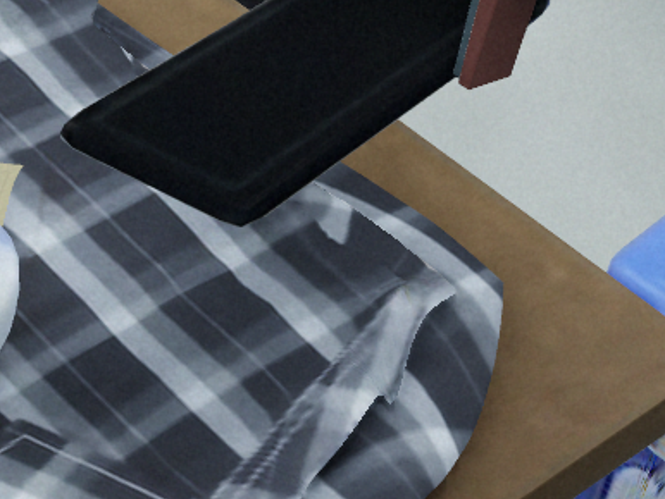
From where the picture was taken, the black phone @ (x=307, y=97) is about 70.2 centimetres away.
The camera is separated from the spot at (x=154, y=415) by 79.6 centimetres.
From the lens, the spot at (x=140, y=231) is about 86.0 centimetres away.
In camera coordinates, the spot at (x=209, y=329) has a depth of 82.6 centimetres.
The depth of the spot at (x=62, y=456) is 78.3 centimetres.
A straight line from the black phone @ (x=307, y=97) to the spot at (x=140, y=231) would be 17.4 centimetres long.
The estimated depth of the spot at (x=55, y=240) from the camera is 85.6 centimetres.
